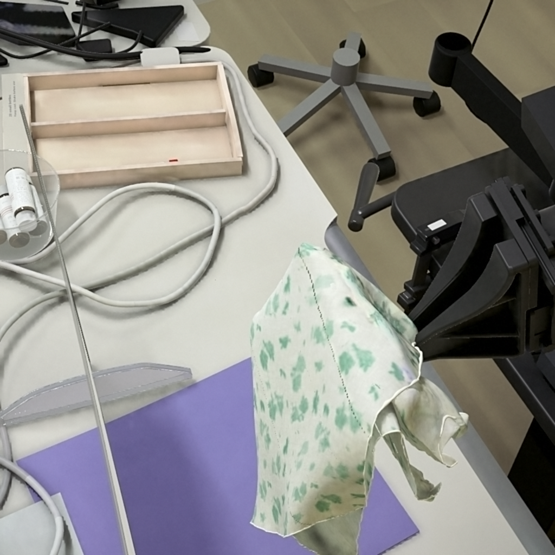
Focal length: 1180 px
- What's the distance to the green patterned cloth seen at (368, 359) from the camera position (m)?
- The distance from the camera to the green patterned cloth seen at (368, 359) comes out to 0.66 m.
- What's the distance to the white cables seen at (147, 57) from the camera position (m)?
- The distance from the camera to the white cables seen at (147, 57) comes out to 1.54 m.
- What's the distance to the small bottle seen at (15, 182) from the camera position (m)?
- The distance from the camera to the small bottle seen at (15, 182) comes out to 1.31 m.
